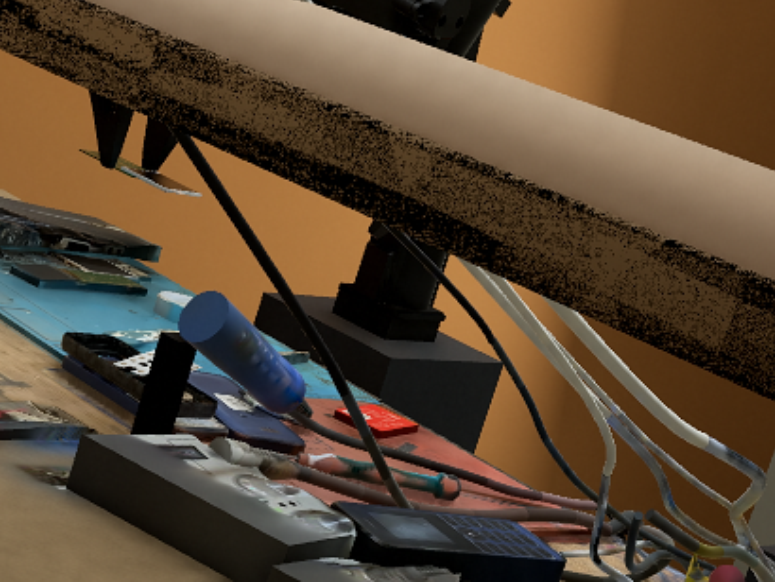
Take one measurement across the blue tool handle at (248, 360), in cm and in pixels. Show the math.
Actual size ≈ 2.8 cm
Opposite edges: (231, 377), (268, 341)
Size in pixels = √((268 − 231)² + (377 − 341)²) = 52 px
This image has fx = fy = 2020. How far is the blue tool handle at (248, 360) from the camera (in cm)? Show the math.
Depth = focal length × actual size ÷ size in pixels = 2020 × 2.8 ÷ 52 = 108.8 cm
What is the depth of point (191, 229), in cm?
223.2
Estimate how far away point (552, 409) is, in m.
2.837
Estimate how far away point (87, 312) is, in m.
1.330
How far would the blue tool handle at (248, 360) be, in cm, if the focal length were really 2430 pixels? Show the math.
Depth = focal length × actual size ÷ size in pixels = 2430 × 2.8 ÷ 52 = 130.8 cm
